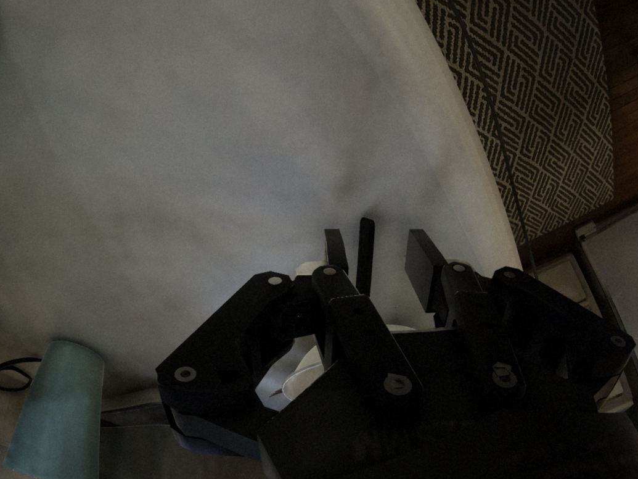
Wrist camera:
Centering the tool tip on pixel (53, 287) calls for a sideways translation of 206 millimetres to the left.
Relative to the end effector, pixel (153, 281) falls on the left.
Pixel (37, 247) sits 193 millimetres from the gripper's fingertips.
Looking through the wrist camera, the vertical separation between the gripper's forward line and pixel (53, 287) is 47 millimetres down.
